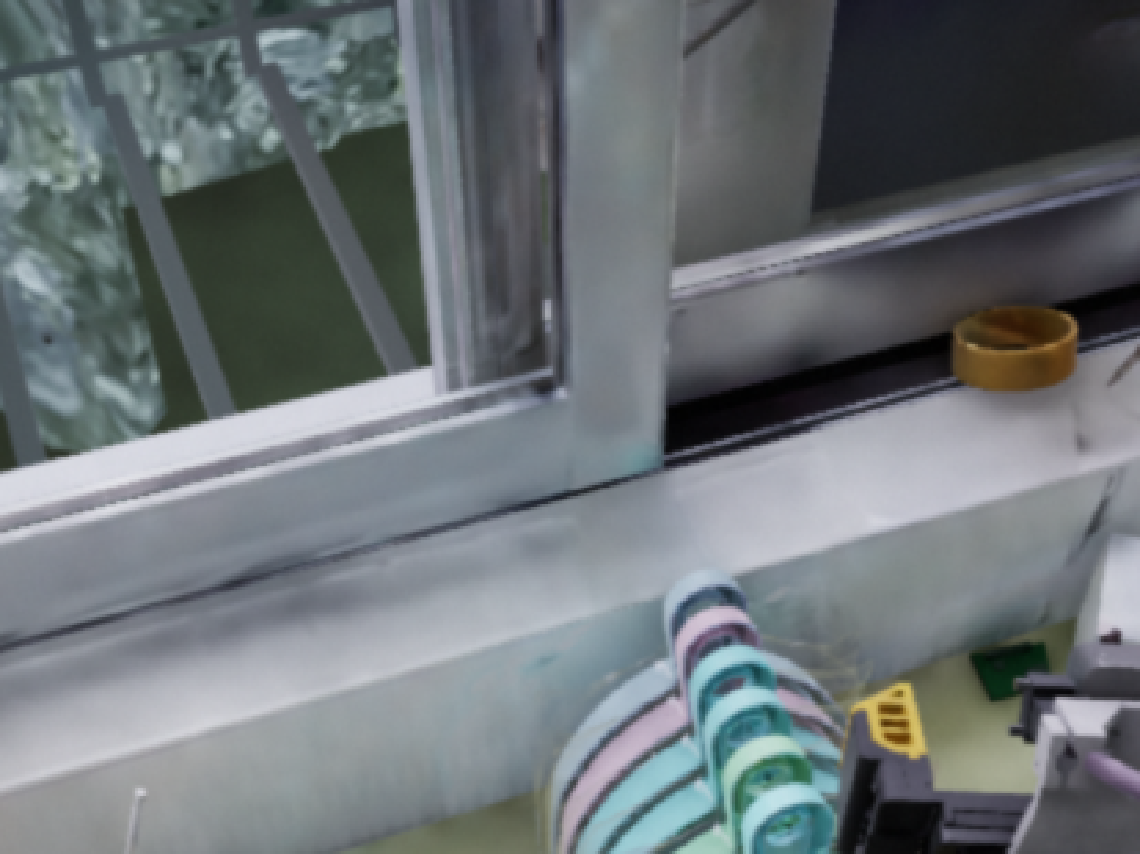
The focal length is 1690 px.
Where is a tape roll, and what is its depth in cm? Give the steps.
Pixel: (1045, 362)
Edge pixels: (953, 348), (1075, 348)
Size in pixels = 1075 - 953 = 122 px
Actual size ≈ 6.6 cm
Distance = focal length × actual size / size in pixels = 1690 × 6.6 / 122 = 91.4 cm
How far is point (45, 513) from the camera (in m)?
0.778
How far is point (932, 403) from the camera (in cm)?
93.6
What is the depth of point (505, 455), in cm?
84.8
